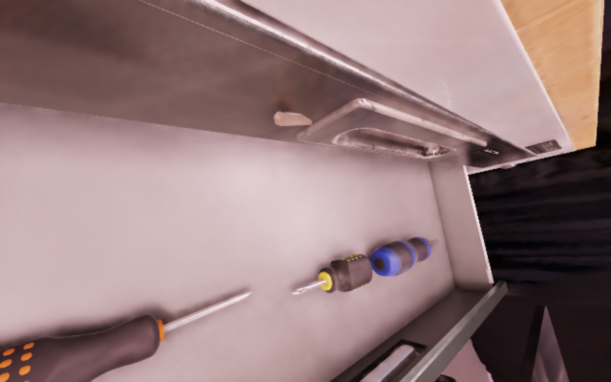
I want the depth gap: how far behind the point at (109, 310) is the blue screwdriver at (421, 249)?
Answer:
About 18.6 cm.
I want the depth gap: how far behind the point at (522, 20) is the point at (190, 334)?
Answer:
About 8.7 cm.
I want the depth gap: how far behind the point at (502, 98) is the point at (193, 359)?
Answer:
About 2.7 cm.
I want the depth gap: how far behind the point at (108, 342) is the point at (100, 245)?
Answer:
About 2.2 cm.
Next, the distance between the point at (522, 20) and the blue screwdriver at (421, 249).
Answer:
About 29.5 cm.
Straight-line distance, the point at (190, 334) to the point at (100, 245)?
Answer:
About 8.1 cm.
